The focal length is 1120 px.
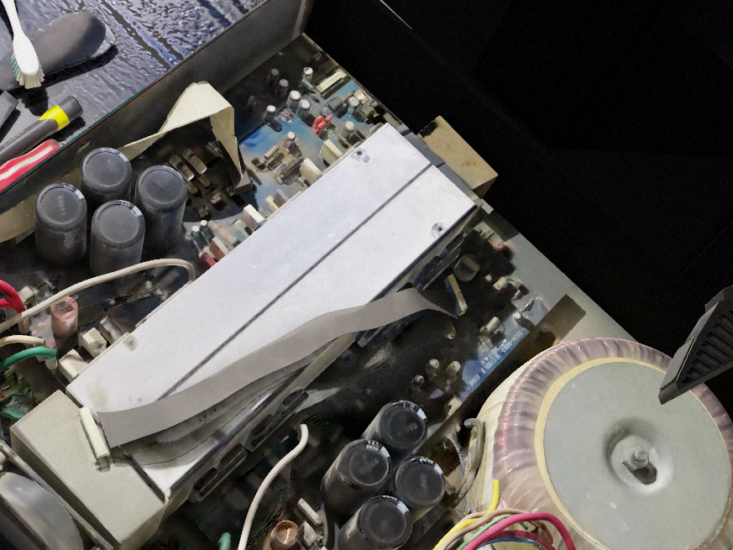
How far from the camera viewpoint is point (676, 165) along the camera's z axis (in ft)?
4.69

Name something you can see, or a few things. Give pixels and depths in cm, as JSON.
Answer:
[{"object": "beige ribbon cable", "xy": [190, 110], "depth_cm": 67.4}]

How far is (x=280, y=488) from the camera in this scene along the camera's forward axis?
25.28 inches

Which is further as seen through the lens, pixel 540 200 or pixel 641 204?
pixel 641 204

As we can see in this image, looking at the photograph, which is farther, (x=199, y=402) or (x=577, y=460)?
(x=577, y=460)

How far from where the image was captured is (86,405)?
0.58 m

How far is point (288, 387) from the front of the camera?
24.47 inches

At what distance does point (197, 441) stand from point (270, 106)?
248 millimetres

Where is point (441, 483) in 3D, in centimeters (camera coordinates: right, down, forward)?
(4.1, 11.3, 61.2)

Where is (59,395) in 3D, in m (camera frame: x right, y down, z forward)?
(-0.159, 0.063, 0.579)

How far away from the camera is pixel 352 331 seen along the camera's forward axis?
62.9cm

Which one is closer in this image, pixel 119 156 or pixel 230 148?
pixel 119 156

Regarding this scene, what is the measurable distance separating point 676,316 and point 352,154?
23.2 cm

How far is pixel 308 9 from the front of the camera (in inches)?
30.54

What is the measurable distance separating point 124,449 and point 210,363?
0.07 meters

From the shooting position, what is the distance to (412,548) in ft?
2.18

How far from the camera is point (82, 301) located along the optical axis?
0.66m

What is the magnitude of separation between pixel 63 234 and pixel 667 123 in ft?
3.32
